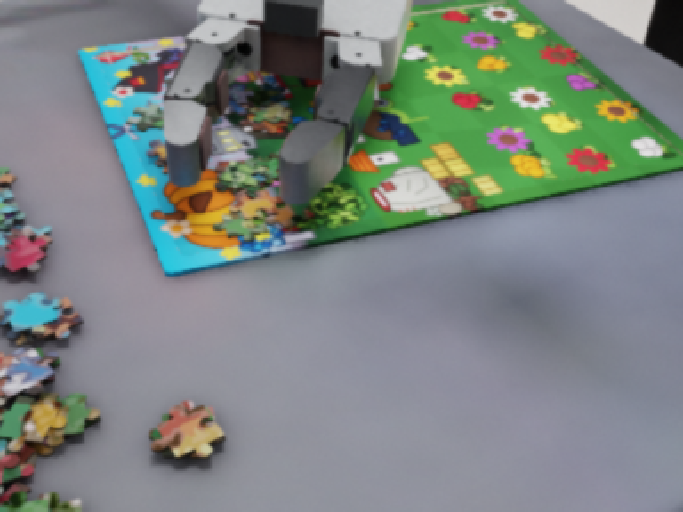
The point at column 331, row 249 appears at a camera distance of 62 cm.
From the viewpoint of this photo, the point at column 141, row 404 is 51 cm away.
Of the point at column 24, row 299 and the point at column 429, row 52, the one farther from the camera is the point at column 429, row 52.
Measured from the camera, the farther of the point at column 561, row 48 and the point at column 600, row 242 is the point at column 561, row 48.
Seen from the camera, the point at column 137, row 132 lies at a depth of 71 cm.
